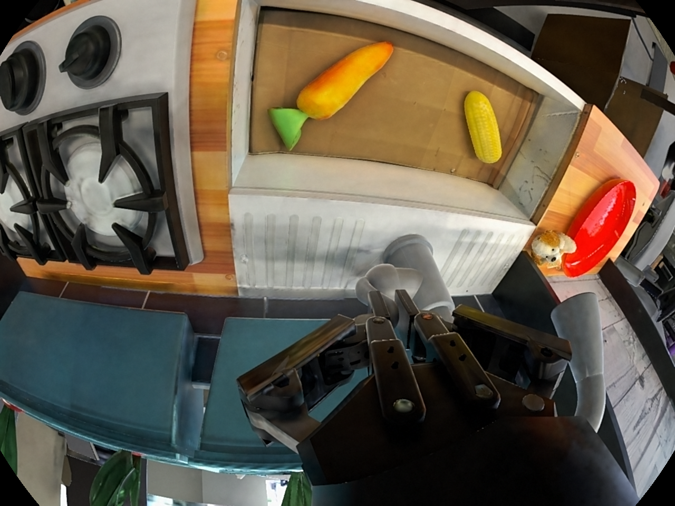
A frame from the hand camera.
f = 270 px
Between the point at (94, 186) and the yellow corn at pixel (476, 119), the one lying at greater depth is the yellow corn at pixel (476, 119).
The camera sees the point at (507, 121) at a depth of two hundred sixty millimetres.
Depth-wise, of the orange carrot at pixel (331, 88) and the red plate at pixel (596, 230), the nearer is the orange carrot.
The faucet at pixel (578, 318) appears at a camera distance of one hundred eighteen millimetres.
